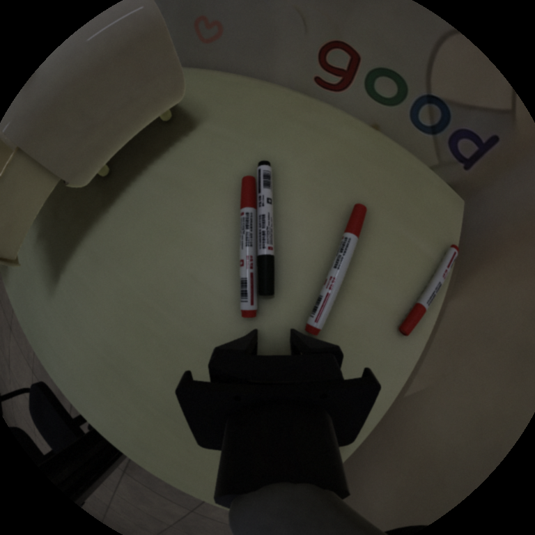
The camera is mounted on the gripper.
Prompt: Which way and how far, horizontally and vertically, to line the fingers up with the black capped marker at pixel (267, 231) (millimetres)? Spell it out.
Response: six millimetres to the left and ninety-two millimetres up

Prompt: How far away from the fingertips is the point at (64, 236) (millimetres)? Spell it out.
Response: three hundred thirty millimetres

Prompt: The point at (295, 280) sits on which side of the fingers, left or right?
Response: right

